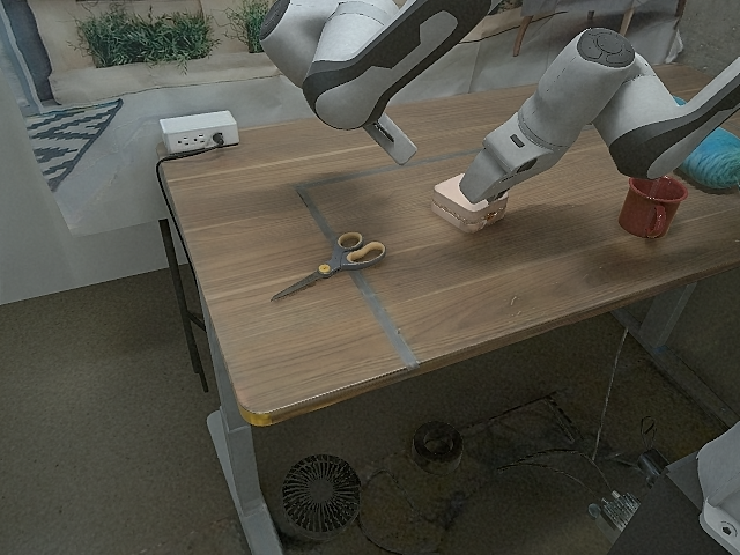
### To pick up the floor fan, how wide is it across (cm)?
21 cm

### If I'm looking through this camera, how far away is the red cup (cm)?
93 cm

